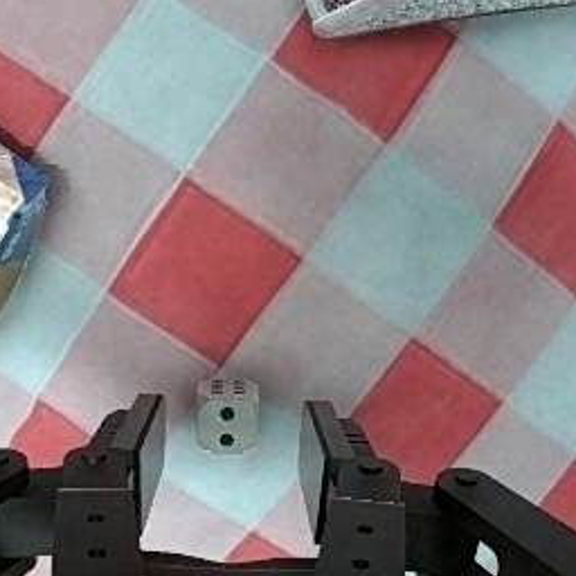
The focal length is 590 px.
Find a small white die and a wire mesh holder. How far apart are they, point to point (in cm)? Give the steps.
Small white die: at (235, 424), depth ≈ 15.6 cm
Wire mesh holder: at (397, 1), depth ≈ 12.2 cm
Gap in the image plane ≈ 10.9 cm
Depth gap = 15.6 − 12.2 = 3.4 cm
Straight-line distance = √(gap in the image plane² + depth gap²) = √(10.9² + 3.4²) = 11.4 cm
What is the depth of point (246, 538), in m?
0.180
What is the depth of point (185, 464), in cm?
17.7
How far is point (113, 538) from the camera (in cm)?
7.5
